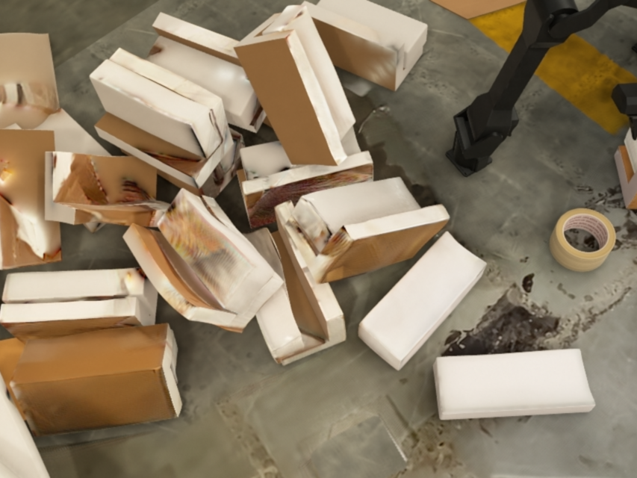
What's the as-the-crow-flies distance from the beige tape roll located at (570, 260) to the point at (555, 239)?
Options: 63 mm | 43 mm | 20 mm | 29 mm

43 mm

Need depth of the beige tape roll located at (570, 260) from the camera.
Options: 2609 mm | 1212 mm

1212 mm

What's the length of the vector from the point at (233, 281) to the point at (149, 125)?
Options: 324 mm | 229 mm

324 mm

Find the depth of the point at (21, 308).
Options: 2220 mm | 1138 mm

1138 mm

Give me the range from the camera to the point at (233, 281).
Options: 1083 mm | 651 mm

1083 mm

